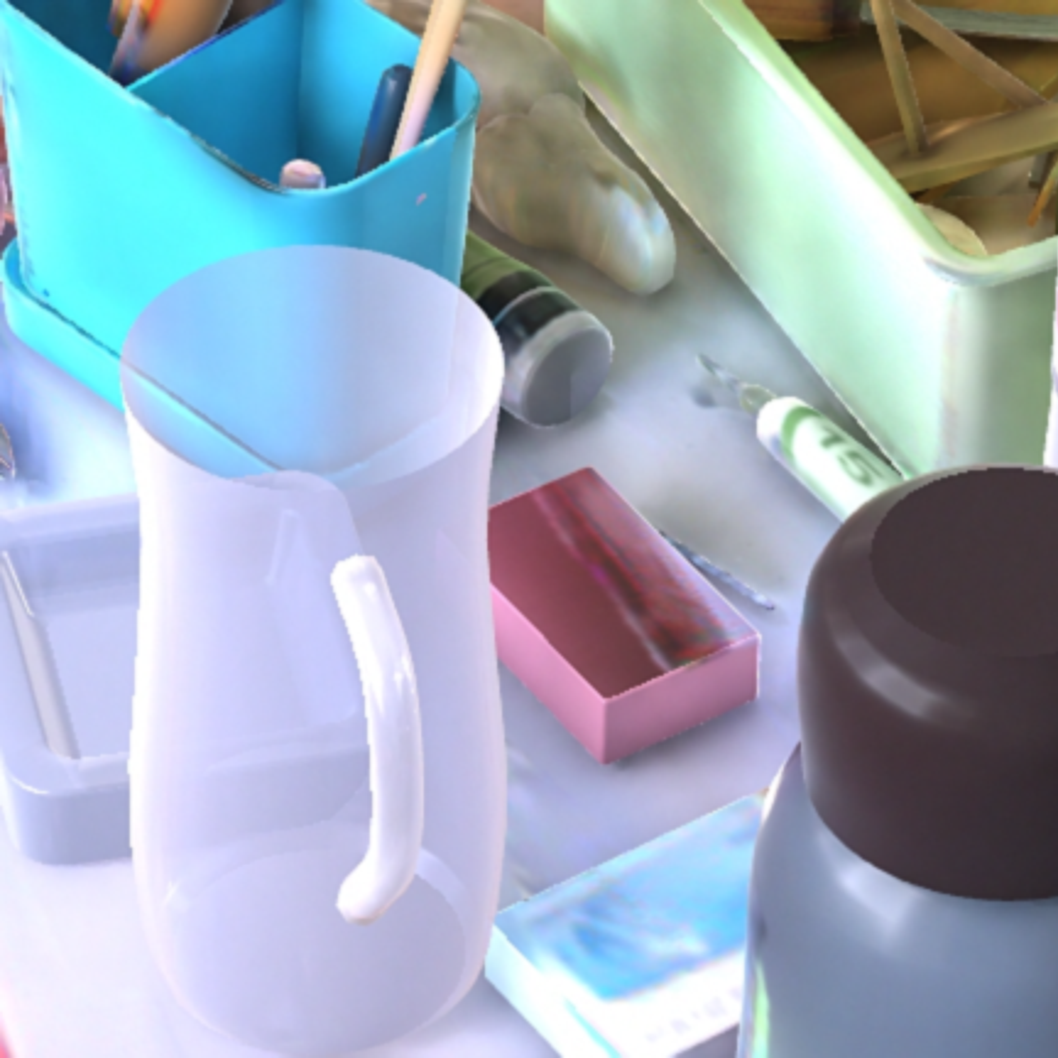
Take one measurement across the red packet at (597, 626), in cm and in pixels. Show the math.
True span ≈ 6.1 cm
Endpoints: (532, 692), (675, 549)
Apparent span = √((675 − 532)² + (692 − 549)²) = 202 px
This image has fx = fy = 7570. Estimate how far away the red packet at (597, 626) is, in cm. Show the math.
Distance = focal length × true span ÷ apparent span = 7570 × 6.1 ÷ 202 = 228.6 cm
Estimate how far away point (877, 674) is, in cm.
189.3
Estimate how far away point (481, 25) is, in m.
2.394
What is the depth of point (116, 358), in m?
2.291
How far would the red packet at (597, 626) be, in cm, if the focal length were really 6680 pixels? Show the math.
Distance = focal length × true span ÷ apparent span = 6680 × 6.1 ÷ 202 = 201.7 cm
